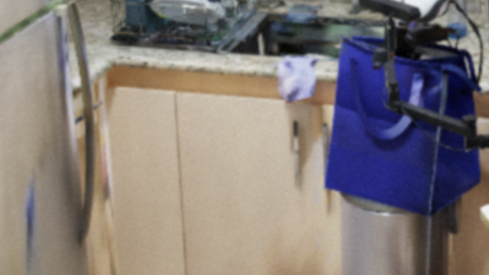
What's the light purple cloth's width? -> 0.10 metres
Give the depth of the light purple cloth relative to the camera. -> 4.13 metres
